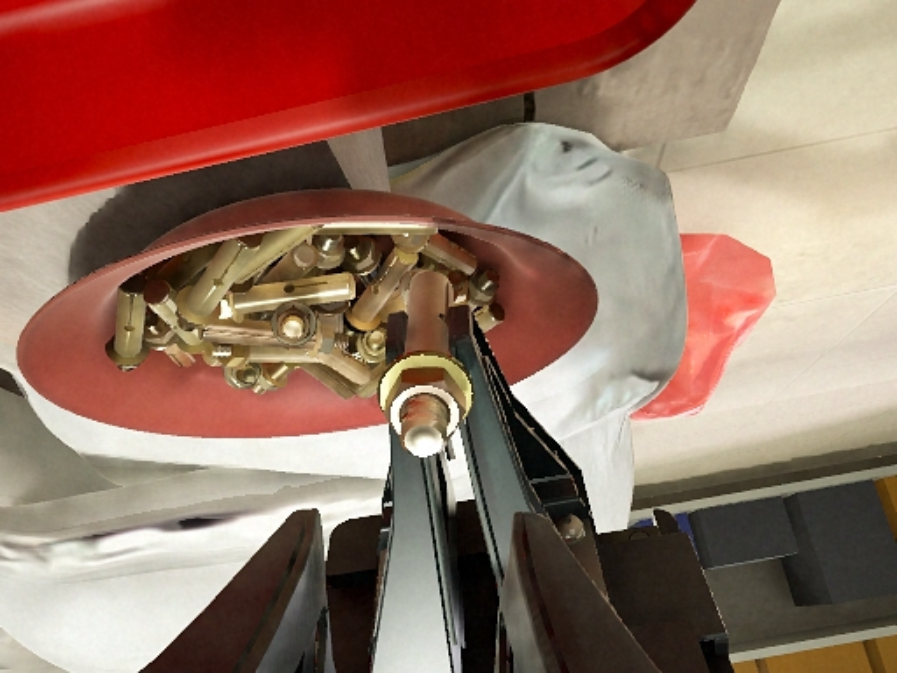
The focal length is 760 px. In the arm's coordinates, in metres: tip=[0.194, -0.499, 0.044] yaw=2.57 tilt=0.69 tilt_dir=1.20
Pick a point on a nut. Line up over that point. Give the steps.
Nut: at (430, 381)
Going straight down, the gripper lands: above the image
Gap right in the image: about 0.007 m
Gap up in the image: about -0.015 m
Image right, in the arm's axes = (cos(yaw), sin(yaw)) = (cos(2.57), sin(2.57)) = (-0.841, 0.541)
Image up, in the arm's axes = (-sin(yaw), cos(yaw)) = (-0.541, -0.841)
Move = gap right * image right + gap up * image up = 0.007 * (-0.841, 0.541) + (-0.015) * (-0.541, -0.841) = (0.002, 0.016) m
New position = tip + move = (0.194, -0.499) + (0.002, 0.016) = (0.196, -0.483) m
Distance to move = sqrt(0.002^2 + 0.016^2) = 0.016 m
Lined up to begin with (within 0.02 m)? 0.016 < 0.02, so yes
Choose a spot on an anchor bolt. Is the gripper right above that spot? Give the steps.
Anchor bolt: at (130, 291)
Going straight down, the gripper lands: above the image
Gap right in the image: about -0.087 m
Gap up in the image: about -0.144 m
Image right, in the arm's axes = (cos(yaw), sin(yaw)) = (cos(2.57), sin(2.57)) = (-0.841, 0.541)
Image up, in the arm's axes = (-sin(yaw), cos(yaw)) = (-0.541, -0.841)
Move = gap right * image right + gap up * image up = -0.087 * (-0.841, 0.541) + (-0.144) * (-0.541, -0.841) = (0.151, 0.074) m
New position = tip + move = (0.194, -0.499) + (0.151, 0.074) = (0.345, -0.425) m
Distance to move = sqrt(0.151^2 + 0.074^2) = 0.168 m
Lined up (within 0.02 m)? 0.168 >= 0.02, so no
